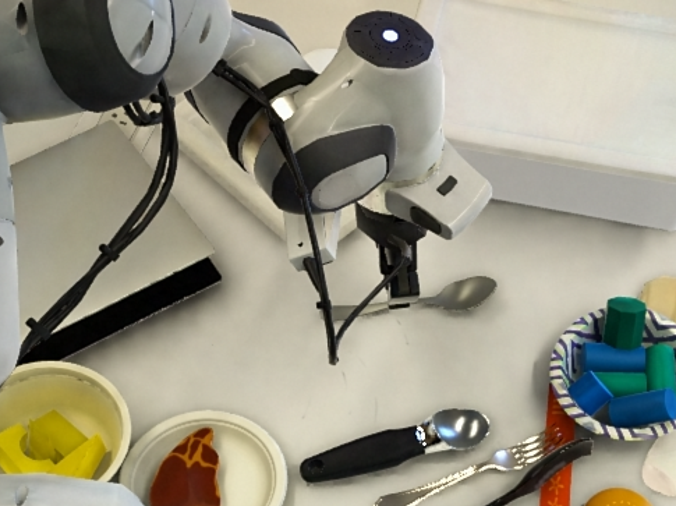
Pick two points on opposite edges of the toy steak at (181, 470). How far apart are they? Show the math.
Physical size ≈ 5.6 cm
Endpoints: (156, 473), (218, 468)
Apparent size = √((218 - 156)² + (473 - 468)²) = 62 px
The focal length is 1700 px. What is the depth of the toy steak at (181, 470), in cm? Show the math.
Depth = focal length · physical size / apparent size = 1700 · 5.6 / 62 = 153.5 cm
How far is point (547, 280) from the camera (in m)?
1.724
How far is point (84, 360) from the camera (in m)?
1.636
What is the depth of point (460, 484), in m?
1.606
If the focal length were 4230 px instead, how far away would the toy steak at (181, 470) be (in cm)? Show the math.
Depth = focal length · physical size / apparent size = 4230 · 5.6 / 62 = 382.1 cm
